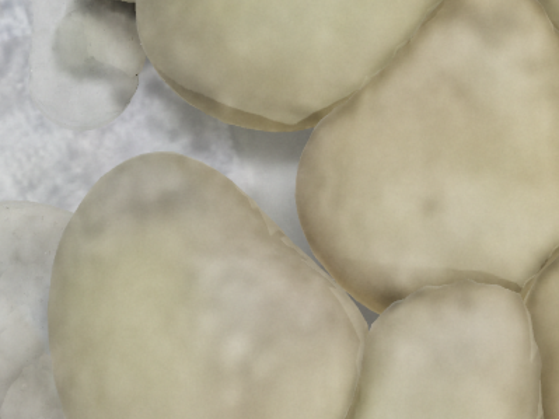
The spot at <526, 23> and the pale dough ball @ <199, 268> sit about 8.3 cm from each other.
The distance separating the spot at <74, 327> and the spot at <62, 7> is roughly 8.7 cm.
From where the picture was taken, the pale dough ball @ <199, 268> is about 55.0 cm away.
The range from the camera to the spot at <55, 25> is 60.8 cm.
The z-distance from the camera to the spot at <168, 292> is 54.8 cm.
